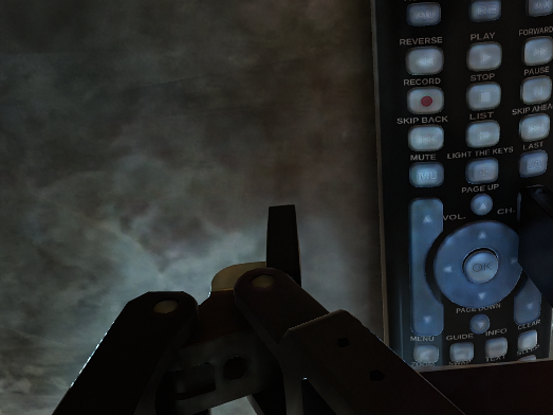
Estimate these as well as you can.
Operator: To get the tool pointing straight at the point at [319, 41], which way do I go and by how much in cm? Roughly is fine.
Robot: 2 centimeters left; 5 centimeters up.
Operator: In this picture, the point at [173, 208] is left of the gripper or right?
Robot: Left.
